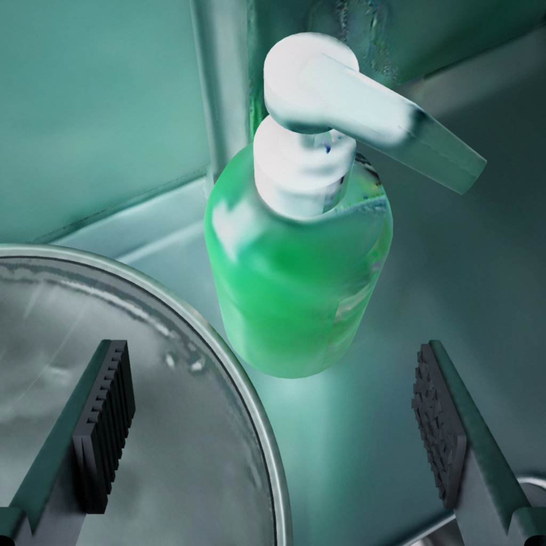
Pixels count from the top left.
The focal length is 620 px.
Input: The spot at <363, 86> is how far from the camera?
A: 15.0 cm
B: 1.7 cm
C: 3.5 cm
D: 7.3 cm
Output: A
Input: For this image, determine the depth of the spot at <253, 418>.
A: 24.6 cm
B: 80.6 cm
C: 13.6 cm
D: 44.5 cm
Output: A
Input: Taking 65 cm as the threshold, is the spot at <306, 9> beyond it from the camera?
A: Yes
B: No
Output: B
Input: Camera distance of the spot at <61, 535>?
A: 19.3 cm
B: 29.0 cm
C: 43.6 cm
D: 12.9 cm
Output: D
Input: What distance is the spot at <276, 294> from the camera at?
A: 11.3 cm
B: 21.3 cm
Output: B
